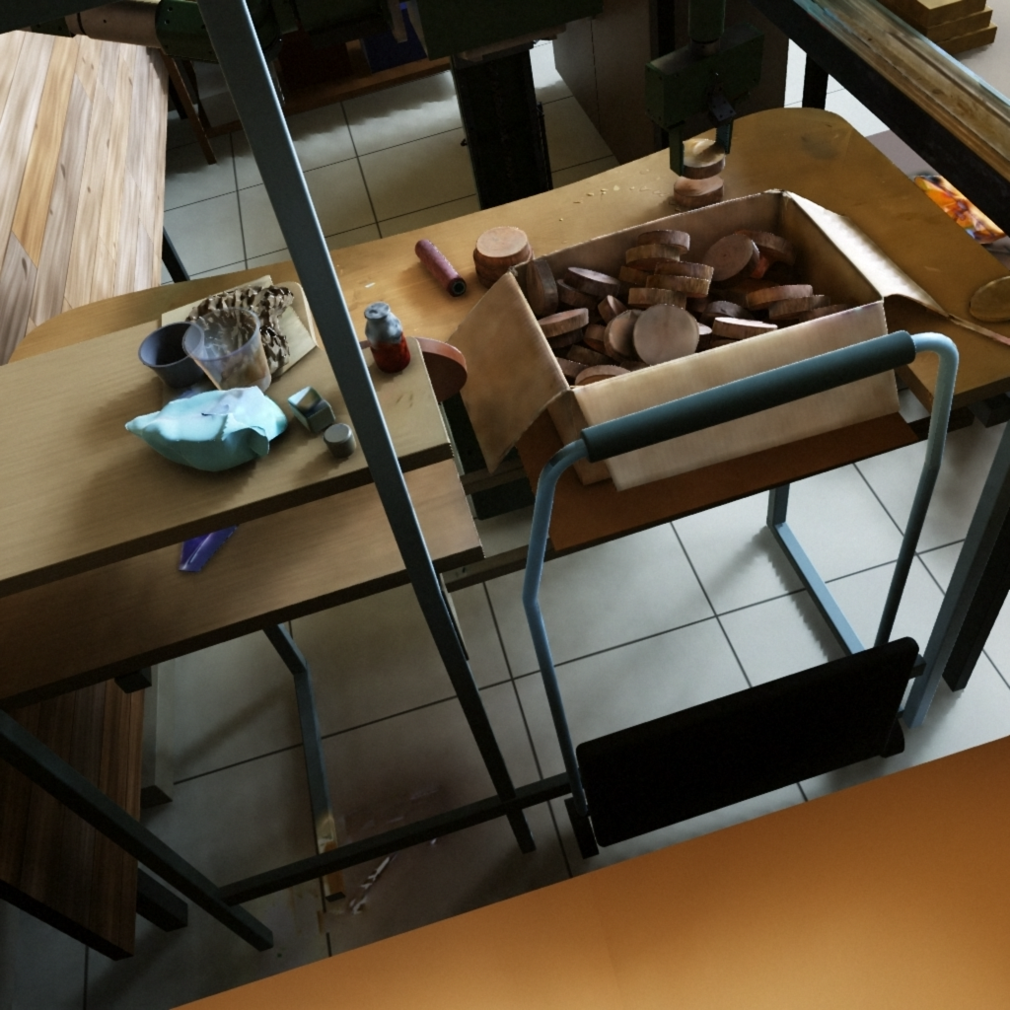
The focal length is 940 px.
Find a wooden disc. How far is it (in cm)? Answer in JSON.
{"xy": [710, 163], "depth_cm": 130.2}
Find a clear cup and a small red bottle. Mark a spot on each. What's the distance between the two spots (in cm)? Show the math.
Clear cup: at (223, 334), depth ≈ 96.6 cm
Small red bottle: at (383, 350), depth ≈ 93.9 cm
Difference in the image plane ≈ 16.8 cm
Depth difference = 96.6 - 93.9 = 2.7 cm
Distance = √(difference in the image plane² + depth difference²) = √(16.8² + 2.7²) = 17.0 cm
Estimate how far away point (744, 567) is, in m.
1.917
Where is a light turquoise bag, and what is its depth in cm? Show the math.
Position in the image: (217, 437)
Edges: (152, 447), (282, 412)
Size in the image = √((282 - 152)² + (447 - 412)²) = 135 px
Real size ≈ 12.8 cm
Distance from the camera = focal length · real size / size in the image = 940 · 12.8 / 135 = 89.1 cm
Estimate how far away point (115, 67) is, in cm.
258.2
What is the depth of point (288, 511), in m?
1.103
